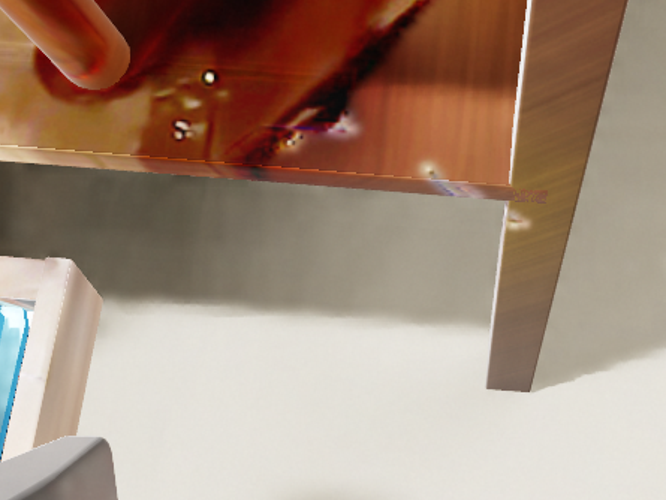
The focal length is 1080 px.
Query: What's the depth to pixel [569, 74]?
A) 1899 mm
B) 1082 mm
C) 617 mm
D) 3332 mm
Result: C) 617 mm
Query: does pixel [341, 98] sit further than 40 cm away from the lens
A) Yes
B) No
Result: A) Yes
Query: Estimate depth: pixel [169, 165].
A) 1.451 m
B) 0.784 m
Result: B) 0.784 m
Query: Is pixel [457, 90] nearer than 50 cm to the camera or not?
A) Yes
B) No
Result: B) No
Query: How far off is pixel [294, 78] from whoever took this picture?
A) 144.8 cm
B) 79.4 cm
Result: B) 79.4 cm
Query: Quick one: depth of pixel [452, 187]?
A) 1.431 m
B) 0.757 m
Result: B) 0.757 m
